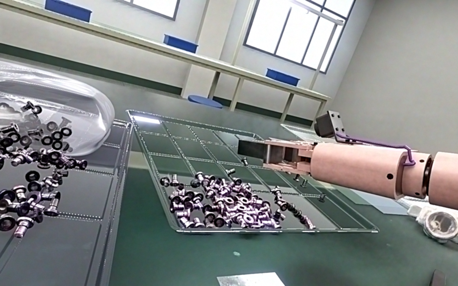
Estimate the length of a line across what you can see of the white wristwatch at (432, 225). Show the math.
Real span ≈ 3.7 cm
Edge pixels: (431, 237), (434, 208)
Span in the image = √((434 − 431)² + (237 − 208)²) = 29 px
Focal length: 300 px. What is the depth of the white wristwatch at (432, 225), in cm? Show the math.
Depth = focal length × real span ÷ span in the image = 300 × 3.7 ÷ 29 = 38.3 cm
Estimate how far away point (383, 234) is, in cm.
35.4
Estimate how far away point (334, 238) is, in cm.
30.5
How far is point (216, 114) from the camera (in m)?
0.69
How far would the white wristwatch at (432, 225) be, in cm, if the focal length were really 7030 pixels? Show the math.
Depth = focal length × real span ÷ span in the image = 7030 × 3.7 ÷ 29 = 896.9 cm
